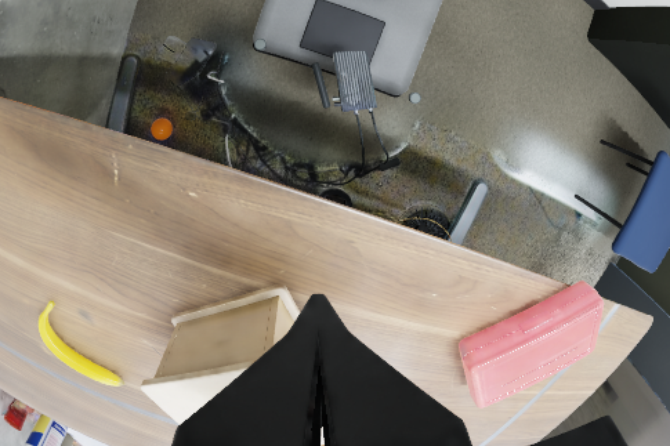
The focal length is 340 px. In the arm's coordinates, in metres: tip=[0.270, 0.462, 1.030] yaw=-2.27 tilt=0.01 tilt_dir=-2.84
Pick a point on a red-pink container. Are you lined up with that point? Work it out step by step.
Red-pink container: at (492, 359)
Where the gripper would land: (314, 90)
Offset right in the image ≈ 0.205 m
Offset up in the image ≈ -0.226 m
Image right, in the arm's axes = (cos(yaw), sin(yaw)) = (cos(-2.27), sin(-2.27)) = (-0.644, -0.765)
Image up, in the arm's axes = (-sin(yaw), cos(yaw)) = (0.765, -0.644)
Move = offset right * image right + offset up * image up = 0.205 * (-0.644, -0.765) + (-0.226) * (0.765, -0.644) = (-0.305, -0.011) m
Goal = tip + move = (0.270, 0.462) + (-0.305, -0.011) = (-0.035, 0.451) m
Distance to move = sqrt((-0.305)^2 + (-0.011)^2) = 0.305 m
Lined up (within 0.02 m)? 0.305 >= 0.02, so no
